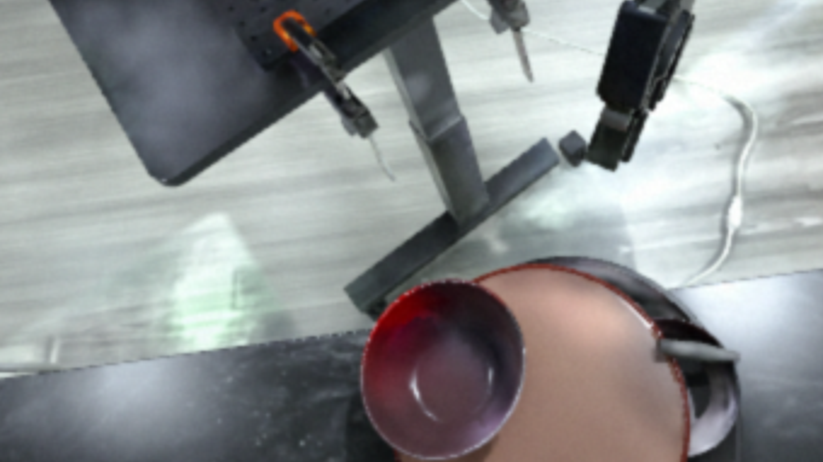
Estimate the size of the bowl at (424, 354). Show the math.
Physical size ≈ 10.7 cm
Opposite edges: (442, 278), (442, 459)
Apparent size = 459 - 278 = 181 px
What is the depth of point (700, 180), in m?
1.487
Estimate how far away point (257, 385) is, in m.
0.536
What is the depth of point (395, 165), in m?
1.568
